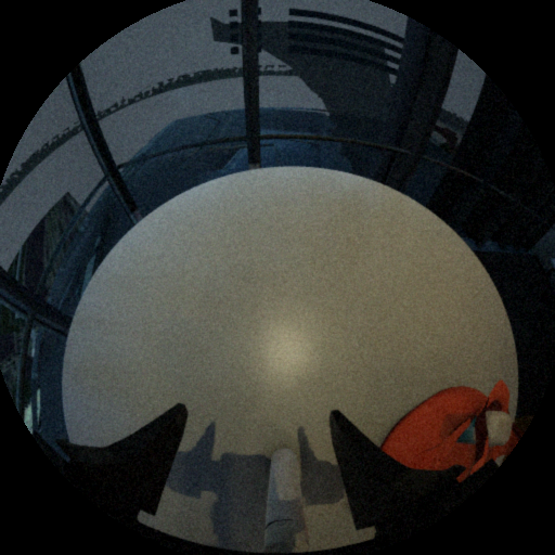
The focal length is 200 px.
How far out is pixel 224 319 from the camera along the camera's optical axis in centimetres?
24.7

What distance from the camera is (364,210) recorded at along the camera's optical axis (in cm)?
36.6

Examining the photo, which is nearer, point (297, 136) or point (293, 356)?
point (293, 356)

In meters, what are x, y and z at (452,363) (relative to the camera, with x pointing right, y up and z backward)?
(0.265, -0.131, -0.203)

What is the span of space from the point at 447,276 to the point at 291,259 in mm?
301

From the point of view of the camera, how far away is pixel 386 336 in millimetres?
233

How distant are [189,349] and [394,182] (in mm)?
1553

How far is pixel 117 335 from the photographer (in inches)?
8.83

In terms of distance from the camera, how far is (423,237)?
0.334m

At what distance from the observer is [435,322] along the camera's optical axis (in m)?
0.240

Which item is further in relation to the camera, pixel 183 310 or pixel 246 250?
pixel 246 250

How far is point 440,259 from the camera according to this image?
30.6cm

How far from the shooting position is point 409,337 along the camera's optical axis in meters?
0.231

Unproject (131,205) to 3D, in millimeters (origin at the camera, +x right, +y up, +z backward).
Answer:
(-957, 473, -1019)

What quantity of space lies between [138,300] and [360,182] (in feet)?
1.716

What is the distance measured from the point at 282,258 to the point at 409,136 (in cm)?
134.5

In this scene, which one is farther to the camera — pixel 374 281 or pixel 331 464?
pixel 374 281
